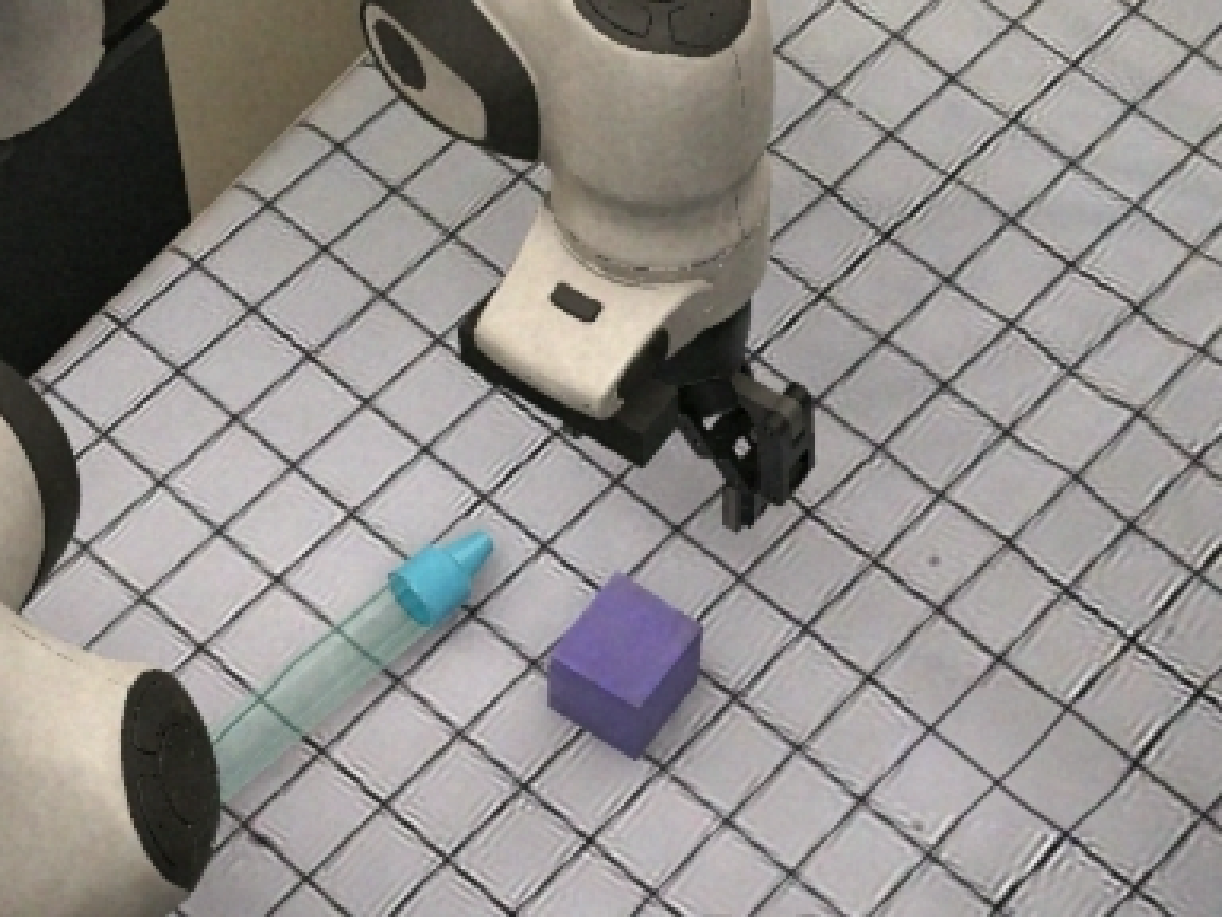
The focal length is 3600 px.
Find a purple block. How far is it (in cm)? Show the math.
Location: (625, 682)
Edge pixels: (582, 728), (666, 602)
Size in the image = sqrt((666 - 582)^2 + (728 - 602)^2) = 151 px
True size: about 7.2 cm
Distance from the camera = focal length * true size / size in the image = 3600 * 7.2 / 151 = 171.7 cm
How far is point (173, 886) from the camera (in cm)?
111.2
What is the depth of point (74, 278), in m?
1.917
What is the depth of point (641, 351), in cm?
140.4
